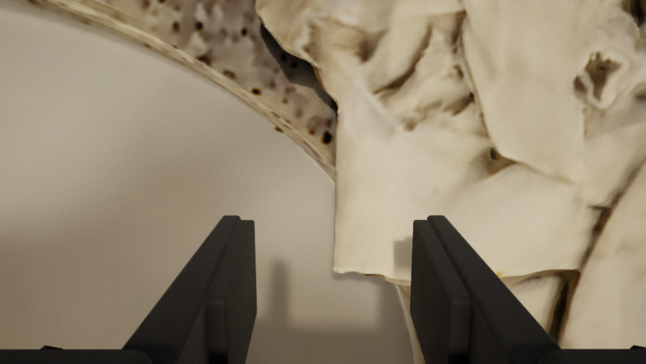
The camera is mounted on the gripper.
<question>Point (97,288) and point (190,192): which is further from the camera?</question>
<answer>Looks like point (97,288).</answer>
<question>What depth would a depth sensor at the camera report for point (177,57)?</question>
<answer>Maybe 204mm.</answer>
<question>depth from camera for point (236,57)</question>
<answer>It's 190mm away.</answer>
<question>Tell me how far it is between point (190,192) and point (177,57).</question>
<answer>That's roughly 89mm.</answer>
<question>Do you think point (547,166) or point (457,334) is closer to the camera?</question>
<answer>Point (457,334) is closest.</answer>
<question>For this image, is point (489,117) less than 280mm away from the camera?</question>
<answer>yes</answer>
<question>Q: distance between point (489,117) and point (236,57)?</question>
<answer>I'd say 83mm.</answer>
